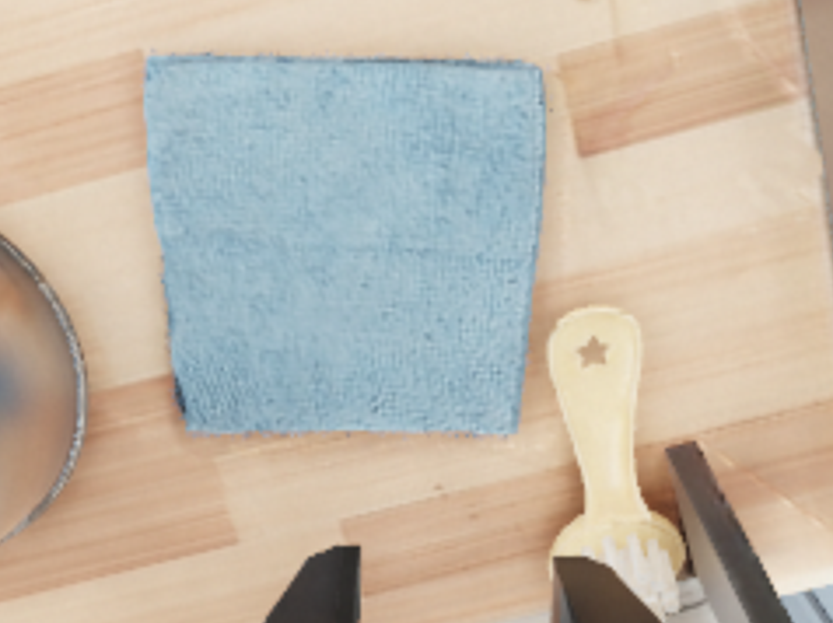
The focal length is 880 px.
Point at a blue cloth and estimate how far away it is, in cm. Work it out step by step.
Location: (295, 208)
Endpoints: (161, 242), (538, 247)
Size in the image = sqrt((538 - 161)^2 + (247 - 242)^2) = 377 px
Physical size ≈ 10.4 cm
Distance = focal length * physical size / size in the image = 880 * 10.4 / 377 = 24.3 cm
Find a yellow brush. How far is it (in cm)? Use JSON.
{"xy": [589, 421], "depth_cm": 26.4}
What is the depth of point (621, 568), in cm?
24.8
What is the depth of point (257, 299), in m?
0.248
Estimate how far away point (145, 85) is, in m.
0.232
